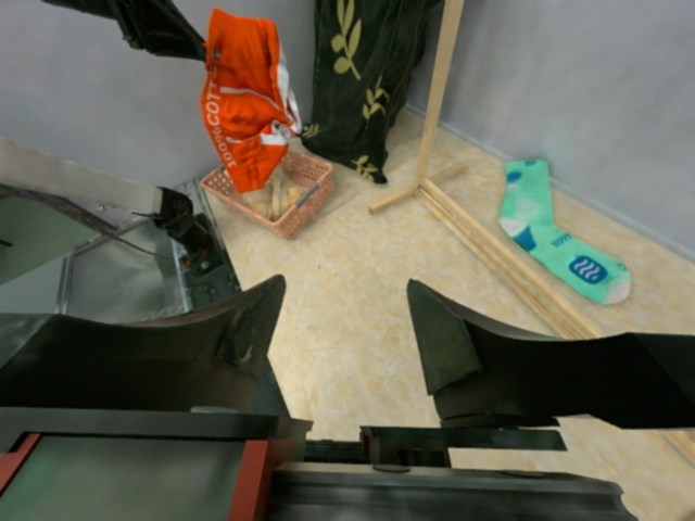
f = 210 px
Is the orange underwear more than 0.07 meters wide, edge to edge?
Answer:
Yes.
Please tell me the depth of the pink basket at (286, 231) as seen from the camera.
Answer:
About 0.486 meters.
